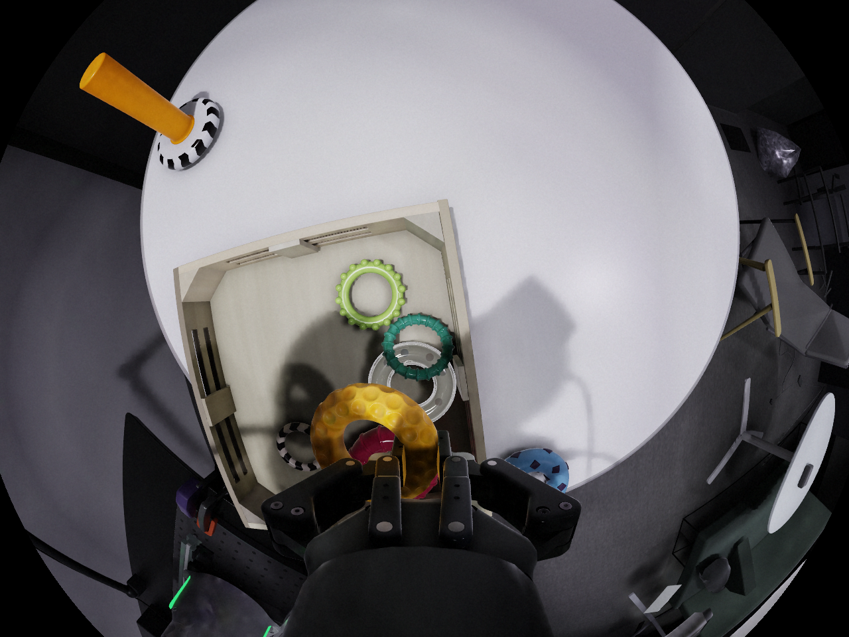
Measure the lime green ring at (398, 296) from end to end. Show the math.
Actual size ~ 6.1 cm
Edges: (347, 317), (393, 271)
Size in pixels = sqrt((393 - 347)**2 + (317 - 271)**2) = 65 px
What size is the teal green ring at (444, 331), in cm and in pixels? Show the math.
Actual size ~ 6.2 cm
Edges: (383, 341), (452, 353)
Size in pixels = sqrt((452 - 383)**2 + (353 - 341)**2) = 70 px
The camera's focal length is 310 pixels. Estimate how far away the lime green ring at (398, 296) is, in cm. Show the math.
Depth = focal length * actual size / size in pixels = 310 * 6.1 / 65 = 29.1 cm
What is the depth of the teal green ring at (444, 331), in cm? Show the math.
Depth = focal length * actual size / size in pixels = 310 * 6.2 / 70 = 27.5 cm
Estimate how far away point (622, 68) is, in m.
0.279
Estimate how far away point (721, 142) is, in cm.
28.5
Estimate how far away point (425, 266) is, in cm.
29.5
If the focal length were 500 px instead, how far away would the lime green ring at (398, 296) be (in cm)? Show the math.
Depth = focal length * actual size / size in pixels = 500 * 6.1 / 65 = 46.9 cm
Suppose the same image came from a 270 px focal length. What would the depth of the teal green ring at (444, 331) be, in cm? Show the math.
Depth = focal length * actual size / size in pixels = 270 * 6.2 / 70 = 23.9 cm
